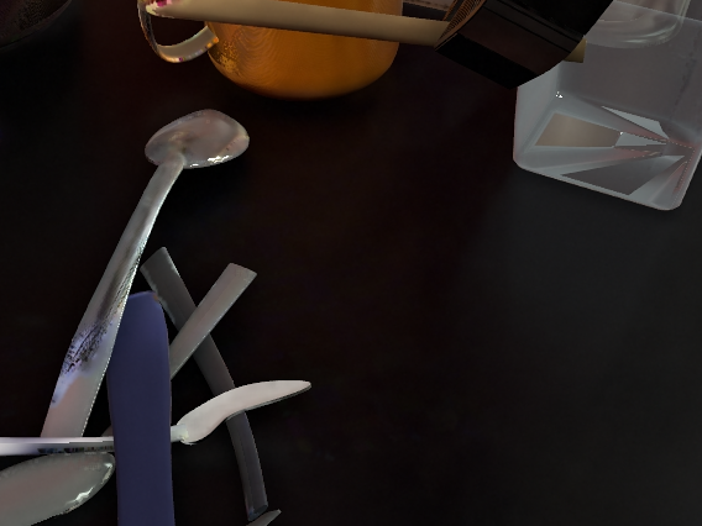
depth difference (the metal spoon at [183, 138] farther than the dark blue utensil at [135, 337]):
6.6 centimeters.
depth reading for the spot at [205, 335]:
35.4 centimeters.
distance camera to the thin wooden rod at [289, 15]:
33.8 centimeters.
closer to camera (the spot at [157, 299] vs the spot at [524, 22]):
The spot at [524, 22].
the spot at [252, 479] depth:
31.5 centimeters.
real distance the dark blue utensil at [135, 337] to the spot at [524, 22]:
15.2 centimeters.
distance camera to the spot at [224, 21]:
34.5 centimeters.
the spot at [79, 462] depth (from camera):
31.6 centimeters.
